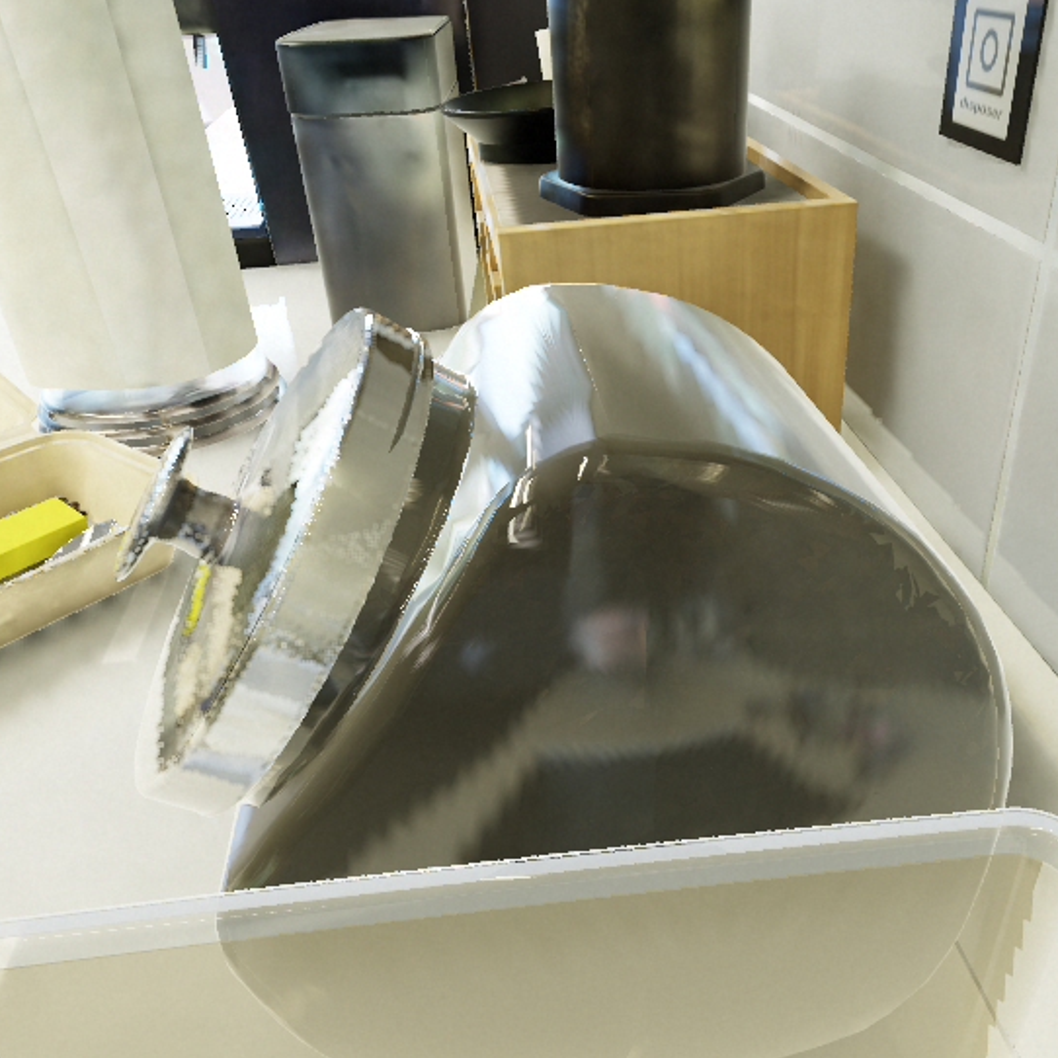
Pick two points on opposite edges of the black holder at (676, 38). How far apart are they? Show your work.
Actual size ~ 6.4 cm
Edges: (552, 71), (749, 63)
Size in the image = sqrt((749 - 552)**2 + (71 - 63)**2) = 197 px
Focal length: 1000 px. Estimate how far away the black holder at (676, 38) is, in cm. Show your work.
Distance = focal length * actual size / size in the image = 1000 * 6.4 / 197 = 32.5 cm
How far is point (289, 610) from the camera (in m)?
0.19
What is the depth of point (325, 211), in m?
0.78
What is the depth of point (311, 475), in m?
0.20
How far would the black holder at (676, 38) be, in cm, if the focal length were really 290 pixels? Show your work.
Distance = focal length * actual size / size in the image = 290 * 6.4 / 197 = 9.4 cm
